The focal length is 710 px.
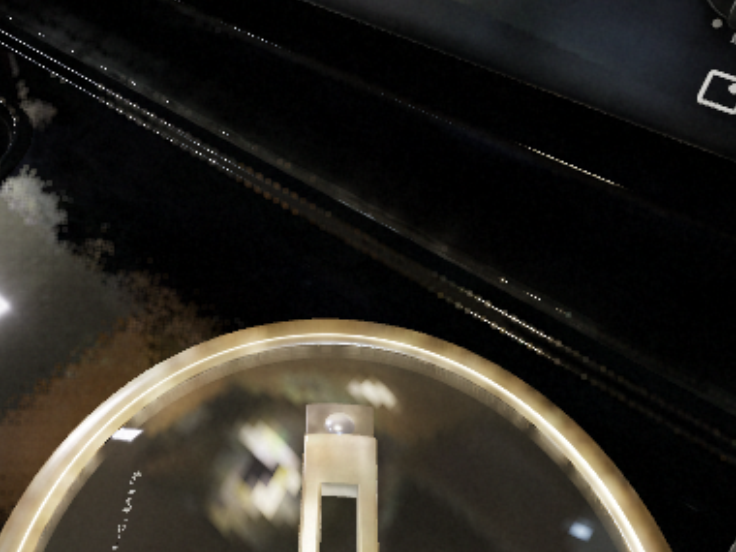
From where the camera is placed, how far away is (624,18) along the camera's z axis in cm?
28.3

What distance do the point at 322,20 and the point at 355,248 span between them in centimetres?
15.1

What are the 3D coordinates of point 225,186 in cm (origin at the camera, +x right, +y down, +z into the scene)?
(-10.0, -6.3, 48.5)

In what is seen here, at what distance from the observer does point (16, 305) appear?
15.87 inches

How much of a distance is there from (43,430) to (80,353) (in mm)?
47

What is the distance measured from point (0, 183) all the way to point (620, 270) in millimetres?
400

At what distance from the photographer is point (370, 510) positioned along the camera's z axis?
0.163 meters

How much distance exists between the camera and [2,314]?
0.398 metres

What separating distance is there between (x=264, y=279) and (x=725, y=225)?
24.3 cm

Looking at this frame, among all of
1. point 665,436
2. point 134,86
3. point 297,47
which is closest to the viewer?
point 665,436

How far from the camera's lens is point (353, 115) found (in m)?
0.431

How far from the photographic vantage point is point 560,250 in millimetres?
396

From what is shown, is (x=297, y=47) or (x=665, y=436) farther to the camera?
(x=297, y=47)

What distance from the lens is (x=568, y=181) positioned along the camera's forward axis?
369mm

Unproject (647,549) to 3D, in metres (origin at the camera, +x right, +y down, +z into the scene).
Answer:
(0.071, 0.068, 0.201)

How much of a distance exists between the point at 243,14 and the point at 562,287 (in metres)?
0.269

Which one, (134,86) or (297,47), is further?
(134,86)

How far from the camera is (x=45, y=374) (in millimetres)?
373

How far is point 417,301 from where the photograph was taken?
0.426 metres

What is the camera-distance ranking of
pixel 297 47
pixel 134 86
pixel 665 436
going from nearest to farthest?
pixel 665 436 < pixel 297 47 < pixel 134 86

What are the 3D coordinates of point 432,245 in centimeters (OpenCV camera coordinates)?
(3.8, -2.1, 44.4)

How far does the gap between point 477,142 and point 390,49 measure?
91mm
